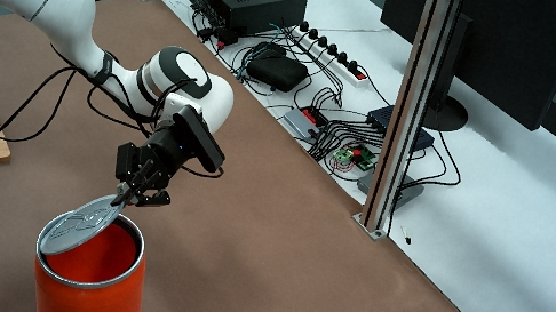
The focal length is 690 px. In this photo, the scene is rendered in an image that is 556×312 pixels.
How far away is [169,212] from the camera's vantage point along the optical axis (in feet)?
4.906

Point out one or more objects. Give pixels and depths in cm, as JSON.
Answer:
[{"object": "silver-grey box", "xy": [300, 118], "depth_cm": 181.7}, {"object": "black pouch", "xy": [287, 78], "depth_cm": 190.6}]

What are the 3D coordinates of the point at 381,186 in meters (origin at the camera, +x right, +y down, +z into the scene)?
(0.215, 0.064, 1.437)

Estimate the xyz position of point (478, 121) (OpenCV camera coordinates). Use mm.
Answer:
(572, -98, 1970)

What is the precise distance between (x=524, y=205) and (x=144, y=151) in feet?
3.297

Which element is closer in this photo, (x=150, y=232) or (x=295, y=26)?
(x=150, y=232)

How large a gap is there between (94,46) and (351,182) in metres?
0.710

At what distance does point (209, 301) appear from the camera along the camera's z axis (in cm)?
132.2

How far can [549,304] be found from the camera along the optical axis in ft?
4.767

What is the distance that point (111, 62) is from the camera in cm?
128.0

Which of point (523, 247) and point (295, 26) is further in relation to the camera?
point (295, 26)

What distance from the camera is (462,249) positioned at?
154.6 centimetres

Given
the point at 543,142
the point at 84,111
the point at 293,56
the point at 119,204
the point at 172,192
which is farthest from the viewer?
the point at 293,56

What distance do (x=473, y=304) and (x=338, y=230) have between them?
1.052 ft

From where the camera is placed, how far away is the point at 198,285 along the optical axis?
4.425 feet

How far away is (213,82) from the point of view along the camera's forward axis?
51.08 inches

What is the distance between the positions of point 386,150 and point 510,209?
1.548ft

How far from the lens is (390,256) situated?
148.0 centimetres
